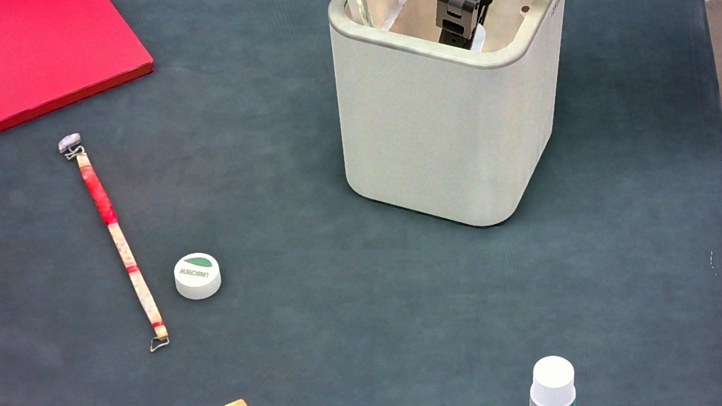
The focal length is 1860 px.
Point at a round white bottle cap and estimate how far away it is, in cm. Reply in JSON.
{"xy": [194, 276], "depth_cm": 126.1}
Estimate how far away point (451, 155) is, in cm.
125.3
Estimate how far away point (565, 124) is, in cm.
136.7
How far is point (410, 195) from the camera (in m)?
1.300
